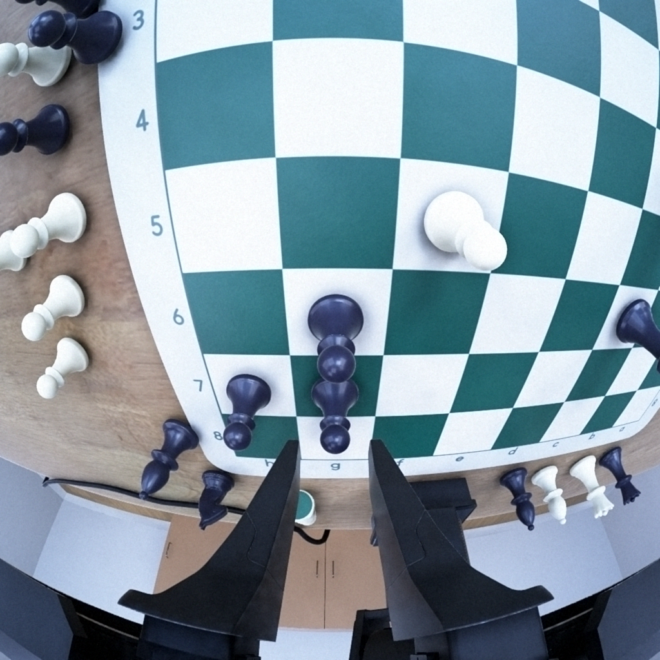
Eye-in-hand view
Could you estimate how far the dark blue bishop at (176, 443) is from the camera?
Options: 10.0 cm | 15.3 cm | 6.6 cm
15.3 cm
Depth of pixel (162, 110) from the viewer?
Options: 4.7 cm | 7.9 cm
7.9 cm
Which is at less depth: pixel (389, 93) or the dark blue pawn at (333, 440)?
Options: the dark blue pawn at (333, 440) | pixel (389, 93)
pixel (389, 93)
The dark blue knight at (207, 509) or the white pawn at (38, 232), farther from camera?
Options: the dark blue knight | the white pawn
the dark blue knight
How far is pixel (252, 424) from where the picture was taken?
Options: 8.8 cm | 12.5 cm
12.5 cm
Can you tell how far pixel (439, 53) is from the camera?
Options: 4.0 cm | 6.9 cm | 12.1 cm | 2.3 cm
6.9 cm
